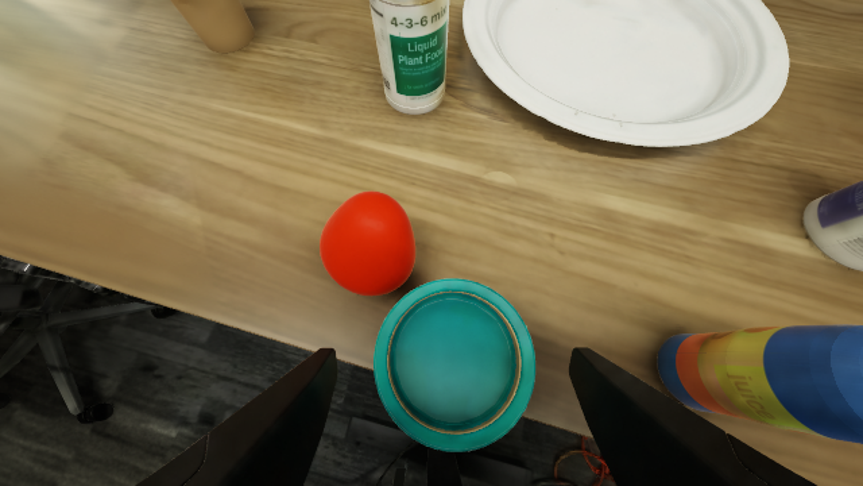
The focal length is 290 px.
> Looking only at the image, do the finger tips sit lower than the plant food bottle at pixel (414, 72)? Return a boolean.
true
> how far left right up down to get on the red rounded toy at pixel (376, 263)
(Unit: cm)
left by 2.9cm, up by 1.7cm
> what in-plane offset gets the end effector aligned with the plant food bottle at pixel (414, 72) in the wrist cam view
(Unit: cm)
left by 1.6cm, up by 10.2cm
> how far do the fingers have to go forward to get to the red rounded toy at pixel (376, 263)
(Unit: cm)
3.7cm
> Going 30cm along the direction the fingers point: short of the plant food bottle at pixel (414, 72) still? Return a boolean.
false
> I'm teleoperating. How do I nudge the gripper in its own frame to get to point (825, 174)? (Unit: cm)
right by 23.7cm, up by 4.5cm, forward by 11.2cm
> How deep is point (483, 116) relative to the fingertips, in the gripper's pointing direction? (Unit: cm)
14.2cm
